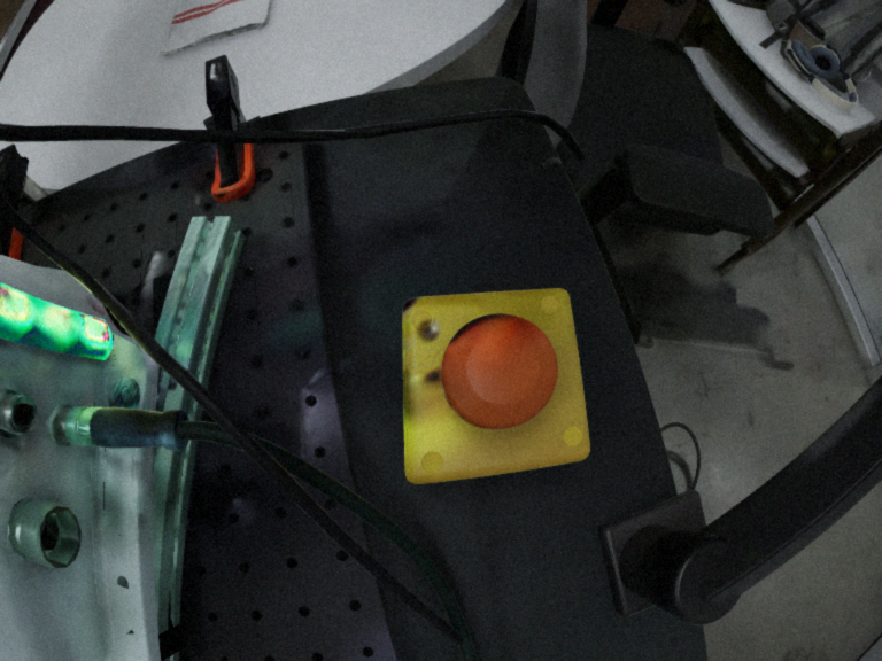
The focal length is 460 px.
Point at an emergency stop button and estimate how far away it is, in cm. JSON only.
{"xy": [512, 375], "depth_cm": 14.1}
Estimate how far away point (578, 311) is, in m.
0.24
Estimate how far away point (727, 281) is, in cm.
115.4
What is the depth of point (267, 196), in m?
0.25
